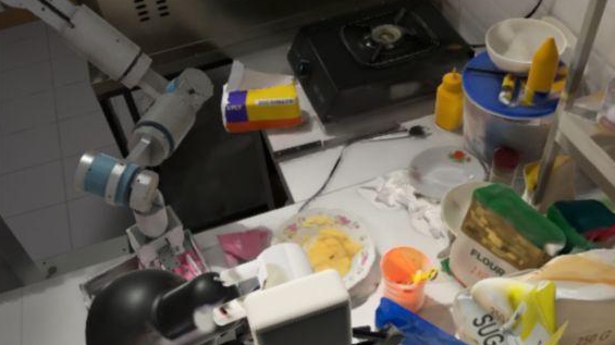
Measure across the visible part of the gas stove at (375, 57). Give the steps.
Physical size ≈ 39.4 cm
Opposite edges: (298, 81), (458, 32)
Size in the image = √((458 − 298)² + (81 − 32)²) = 167 px
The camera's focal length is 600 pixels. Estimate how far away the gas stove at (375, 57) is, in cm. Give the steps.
Depth = focal length × physical size ÷ size in the image = 600 × 39.4 ÷ 167 = 141.6 cm
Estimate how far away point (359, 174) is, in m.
1.322
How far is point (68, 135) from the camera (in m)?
2.879
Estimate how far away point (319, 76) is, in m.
1.420
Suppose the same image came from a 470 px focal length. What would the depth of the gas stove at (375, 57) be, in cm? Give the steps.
Depth = focal length × physical size ÷ size in the image = 470 × 39.4 ÷ 167 = 110.9 cm
